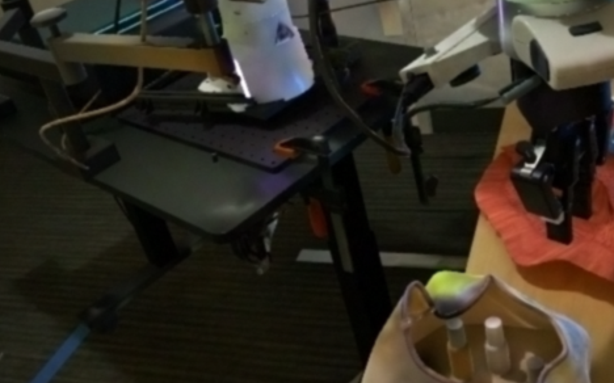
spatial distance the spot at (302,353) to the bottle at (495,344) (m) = 1.3
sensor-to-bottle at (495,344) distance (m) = 0.6
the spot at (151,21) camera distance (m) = 1.5
